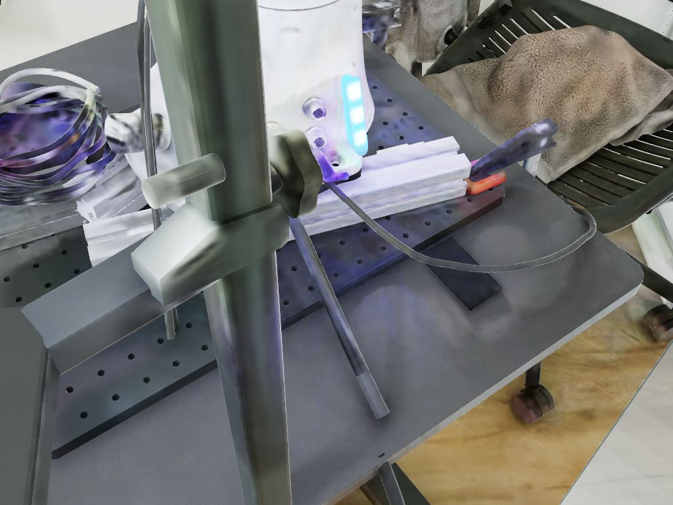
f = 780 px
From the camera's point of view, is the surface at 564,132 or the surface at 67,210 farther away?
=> The surface at 564,132.
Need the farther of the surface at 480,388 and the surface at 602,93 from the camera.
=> The surface at 602,93.
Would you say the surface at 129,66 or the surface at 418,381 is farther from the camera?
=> The surface at 129,66.
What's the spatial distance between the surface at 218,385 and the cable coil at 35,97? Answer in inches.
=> 12 inches.
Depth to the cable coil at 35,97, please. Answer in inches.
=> 27 inches.
